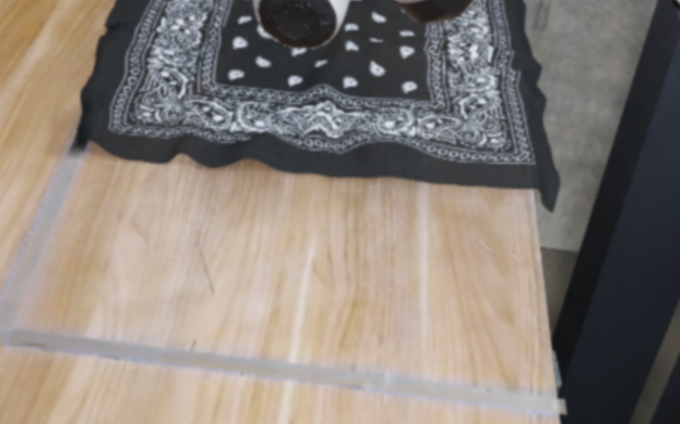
What distance separates point <162, 232> from the camera?
Relative to the camera, point <162, 232> sits at a depth of 0.966 metres.

Distance from camera to point <183, 155> minus distance to point <469, 329>: what is it?
Measured from the camera, point <183, 155> sits behind point <469, 329> by 0.158 metres.

Estimate the camera's range to point <328, 23>.
Seen from the camera, point <328, 23> lies at a depth of 0.888 metres.

Find which of point <652, 39> and point <420, 220> lies farther from the camera.
Of point <652, 39> and point <420, 220>, the more remote from the camera is point <652, 39>.

